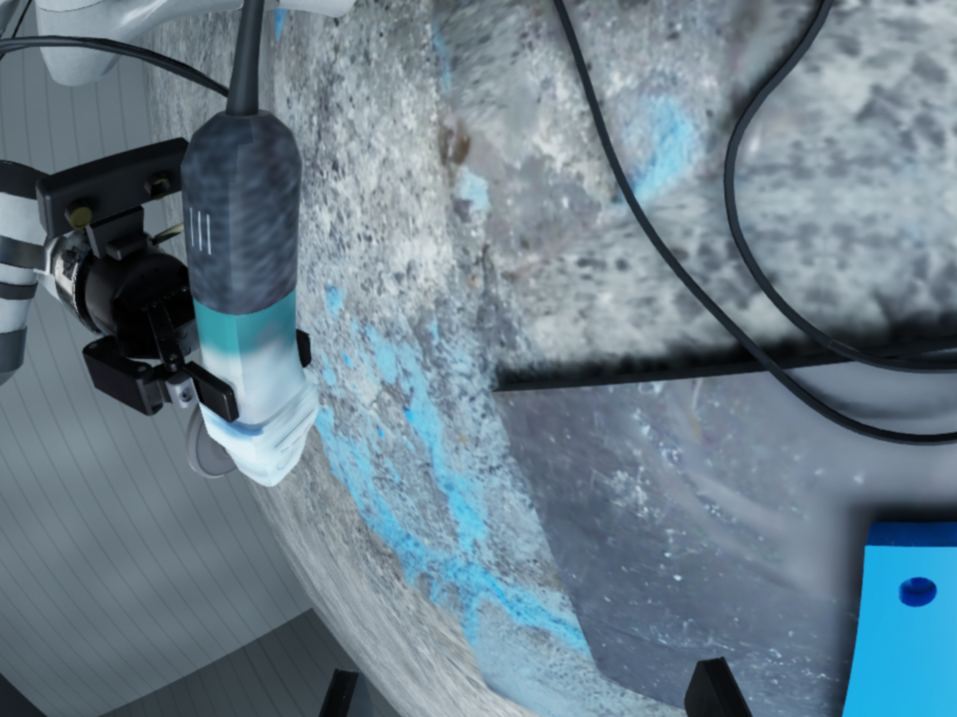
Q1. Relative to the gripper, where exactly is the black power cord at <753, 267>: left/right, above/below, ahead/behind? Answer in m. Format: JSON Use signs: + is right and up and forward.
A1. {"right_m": 0.146, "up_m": 0.103, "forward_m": 0.173}

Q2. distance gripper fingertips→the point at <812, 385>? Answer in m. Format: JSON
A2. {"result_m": 0.241}

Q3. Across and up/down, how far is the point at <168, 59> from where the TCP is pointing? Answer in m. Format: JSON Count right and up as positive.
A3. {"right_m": -0.159, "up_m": 0.204}

